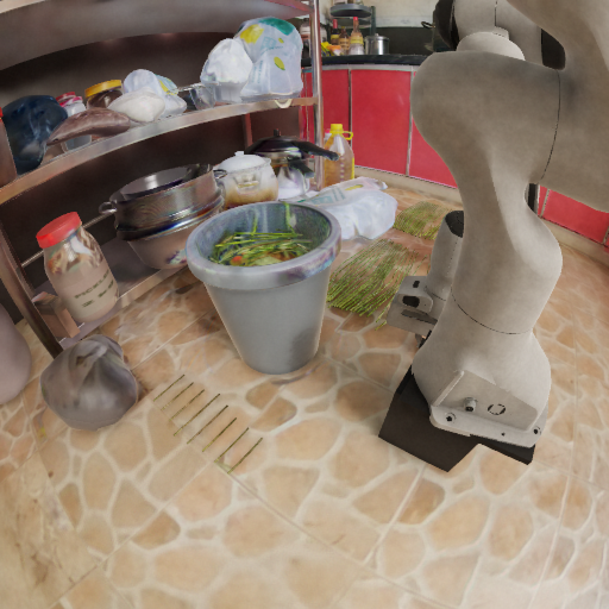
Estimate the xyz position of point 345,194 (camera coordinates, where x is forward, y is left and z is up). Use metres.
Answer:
(0.949, -0.137, 0.368)

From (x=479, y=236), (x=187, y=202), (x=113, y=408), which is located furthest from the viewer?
(x=187, y=202)

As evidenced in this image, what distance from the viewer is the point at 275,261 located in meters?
0.488

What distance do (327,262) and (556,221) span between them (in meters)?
1.279

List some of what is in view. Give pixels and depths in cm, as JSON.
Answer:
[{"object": "white printed bag", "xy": [271, 48], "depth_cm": 71.3}, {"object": "black handled pot", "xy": [283, 152], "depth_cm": 94.0}, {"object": "grey bag", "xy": [77, 387], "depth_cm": 43.1}, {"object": "crumpled white bag", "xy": [232, 75], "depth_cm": 68.4}]

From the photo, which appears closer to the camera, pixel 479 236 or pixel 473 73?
pixel 473 73

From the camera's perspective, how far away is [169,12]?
50.9cm

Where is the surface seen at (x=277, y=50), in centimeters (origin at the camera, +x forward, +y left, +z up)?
(73.4, 8.8, 83.8)

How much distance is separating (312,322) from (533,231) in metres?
0.376

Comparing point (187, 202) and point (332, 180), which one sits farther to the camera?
point (332, 180)

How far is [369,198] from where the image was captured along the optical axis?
883 millimetres

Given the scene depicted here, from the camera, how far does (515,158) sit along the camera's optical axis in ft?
0.546

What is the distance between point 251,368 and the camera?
0.595 metres

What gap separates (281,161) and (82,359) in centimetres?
85.6

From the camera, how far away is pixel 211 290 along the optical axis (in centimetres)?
45.0

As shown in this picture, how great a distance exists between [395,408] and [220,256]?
409 millimetres

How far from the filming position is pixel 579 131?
0.118 metres

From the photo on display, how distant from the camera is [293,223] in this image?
0.569 m
